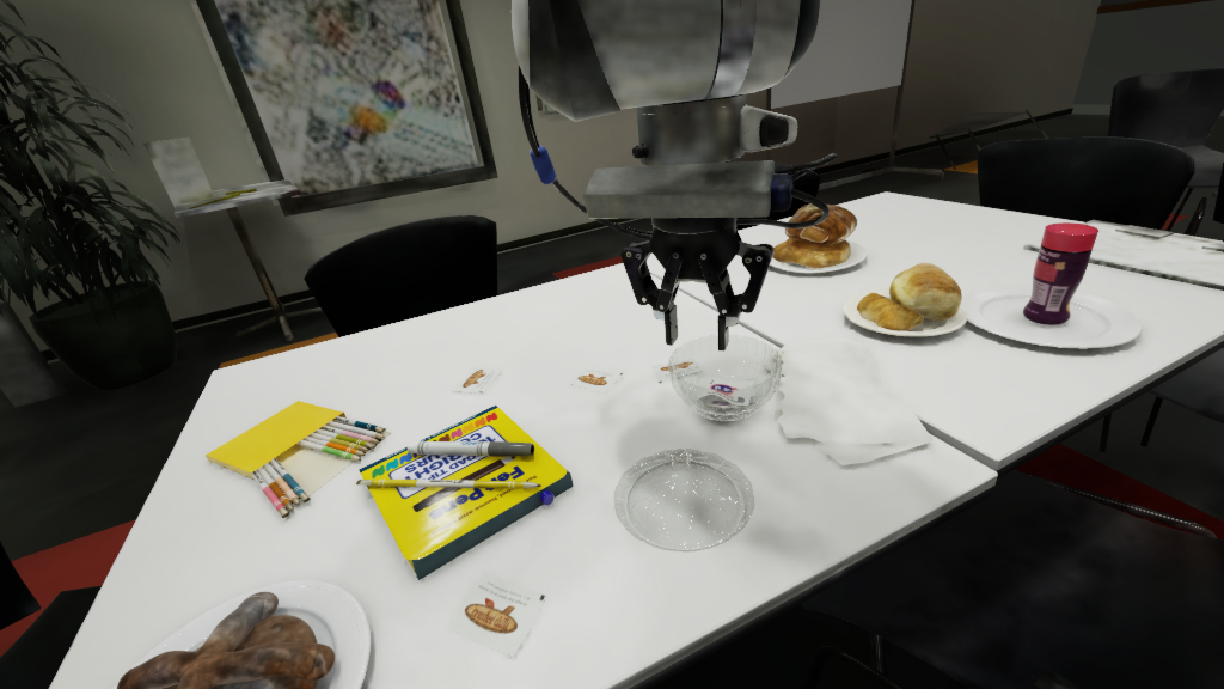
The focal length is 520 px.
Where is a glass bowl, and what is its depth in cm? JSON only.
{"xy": [760, 354], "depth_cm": 61.8}
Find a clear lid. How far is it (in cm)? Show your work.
Pixel: (703, 493)
Edge pixels: (614, 500), (754, 500)
Size in the image = 754 - 614 = 140 px
Real size ~ 12.4 cm
Depth = focal length * real size / size in the image = 520 * 12.4 / 140 = 46.1 cm
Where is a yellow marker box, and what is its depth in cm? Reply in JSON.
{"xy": [438, 541], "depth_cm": 45.0}
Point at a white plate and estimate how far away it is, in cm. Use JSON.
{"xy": [1083, 324], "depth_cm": 66.7}
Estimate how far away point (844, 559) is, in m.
0.411
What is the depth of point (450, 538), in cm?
45.1
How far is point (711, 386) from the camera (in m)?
0.593
